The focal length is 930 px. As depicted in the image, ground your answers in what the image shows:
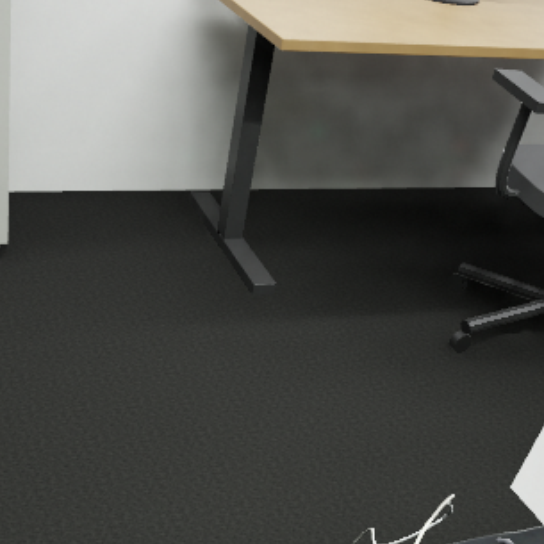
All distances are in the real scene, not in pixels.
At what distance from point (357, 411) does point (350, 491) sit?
0.309m

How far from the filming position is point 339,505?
1.937m

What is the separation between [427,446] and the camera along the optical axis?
2181 millimetres

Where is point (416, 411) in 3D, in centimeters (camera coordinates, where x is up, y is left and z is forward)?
(-34.4, -35.2, 230.7)

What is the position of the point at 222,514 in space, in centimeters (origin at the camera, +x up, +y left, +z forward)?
(-49.3, 9.9, 184.5)

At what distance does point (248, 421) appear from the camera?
2.145 meters

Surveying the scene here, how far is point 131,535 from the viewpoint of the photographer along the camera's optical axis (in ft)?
5.714

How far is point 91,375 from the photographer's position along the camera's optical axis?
2201 millimetres

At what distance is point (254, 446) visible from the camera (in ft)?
6.773

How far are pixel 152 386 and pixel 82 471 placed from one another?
0.369 m

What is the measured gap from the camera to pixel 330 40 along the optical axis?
7.741ft

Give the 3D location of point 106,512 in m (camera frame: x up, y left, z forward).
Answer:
(-0.479, 0.328, 1.786)

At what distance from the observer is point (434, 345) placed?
2.612 metres

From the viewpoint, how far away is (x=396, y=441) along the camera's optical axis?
85.79 inches
